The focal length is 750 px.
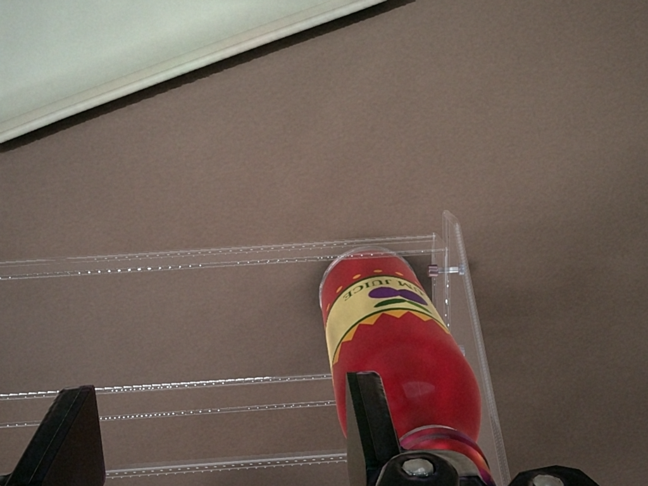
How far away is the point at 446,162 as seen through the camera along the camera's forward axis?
0.361 meters

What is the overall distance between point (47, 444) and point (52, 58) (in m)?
0.252

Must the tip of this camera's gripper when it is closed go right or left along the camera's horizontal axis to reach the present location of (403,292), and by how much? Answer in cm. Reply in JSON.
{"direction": "right", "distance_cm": 5.3}

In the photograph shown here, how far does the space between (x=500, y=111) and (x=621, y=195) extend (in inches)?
2.97

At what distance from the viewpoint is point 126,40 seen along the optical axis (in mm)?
337

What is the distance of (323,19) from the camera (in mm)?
328

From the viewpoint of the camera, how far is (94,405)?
15.1 cm

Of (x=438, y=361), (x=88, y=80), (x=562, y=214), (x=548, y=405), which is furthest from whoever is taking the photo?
(x=548, y=405)

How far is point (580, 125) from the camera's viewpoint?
0.361 m

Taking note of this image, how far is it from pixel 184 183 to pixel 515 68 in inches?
6.54

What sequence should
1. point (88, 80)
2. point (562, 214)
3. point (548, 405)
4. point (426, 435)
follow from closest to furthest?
point (426, 435) < point (88, 80) < point (562, 214) < point (548, 405)

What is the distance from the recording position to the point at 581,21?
349 millimetres

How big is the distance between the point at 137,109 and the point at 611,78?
0.224 metres

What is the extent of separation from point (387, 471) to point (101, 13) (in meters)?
0.282

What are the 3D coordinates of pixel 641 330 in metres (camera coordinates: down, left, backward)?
(0.045, -0.165, -0.387)

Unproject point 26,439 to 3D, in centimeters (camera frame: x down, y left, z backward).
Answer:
(10.1, 15.3, -38.4)

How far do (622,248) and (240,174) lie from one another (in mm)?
194

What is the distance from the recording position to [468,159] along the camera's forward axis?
0.362 meters

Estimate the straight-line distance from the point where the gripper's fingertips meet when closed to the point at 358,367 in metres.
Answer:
0.086

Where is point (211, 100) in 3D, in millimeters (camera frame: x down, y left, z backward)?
(-67, 52, -349)

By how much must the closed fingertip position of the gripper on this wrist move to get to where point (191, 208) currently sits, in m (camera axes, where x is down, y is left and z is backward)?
(-0.053, 0.042, -0.199)

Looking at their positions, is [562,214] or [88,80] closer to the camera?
[88,80]

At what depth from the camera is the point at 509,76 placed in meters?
0.353

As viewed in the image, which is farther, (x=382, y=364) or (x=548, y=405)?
(x=548, y=405)

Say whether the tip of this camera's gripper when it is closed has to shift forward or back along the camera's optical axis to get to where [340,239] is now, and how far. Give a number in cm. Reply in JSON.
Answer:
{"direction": "forward", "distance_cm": 20.7}

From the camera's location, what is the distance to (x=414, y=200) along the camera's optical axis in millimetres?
365
